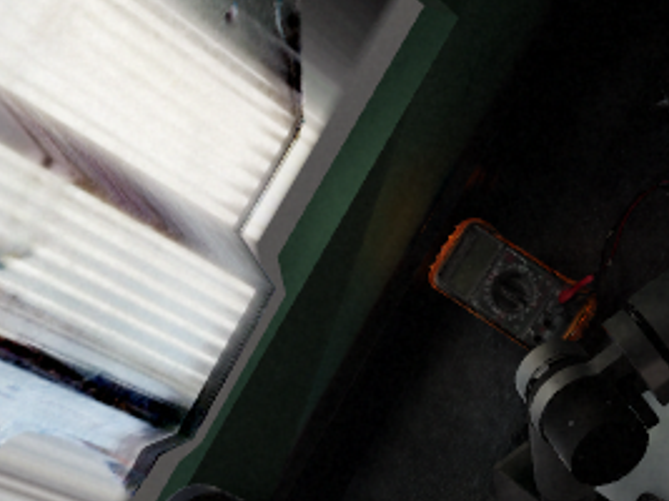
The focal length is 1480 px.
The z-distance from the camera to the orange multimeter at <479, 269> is 5.3 feet.
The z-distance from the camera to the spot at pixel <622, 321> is 3.7 feet.
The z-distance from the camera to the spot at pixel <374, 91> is 5.5 feet.
